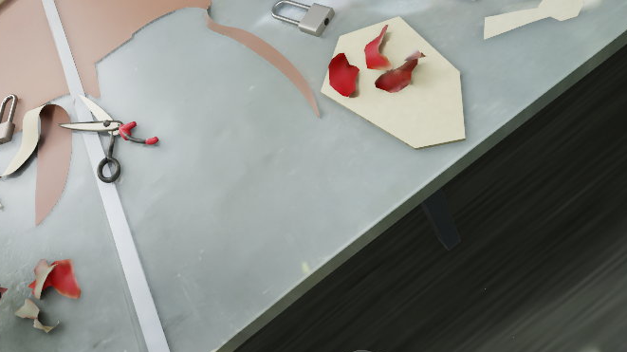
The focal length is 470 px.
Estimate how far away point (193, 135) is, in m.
0.700
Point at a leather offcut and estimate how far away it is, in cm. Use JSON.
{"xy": [67, 282], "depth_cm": 65.9}
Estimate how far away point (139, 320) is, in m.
0.591
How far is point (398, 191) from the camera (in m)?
0.543
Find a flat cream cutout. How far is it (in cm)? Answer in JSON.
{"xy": [558, 4], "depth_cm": 57.2}
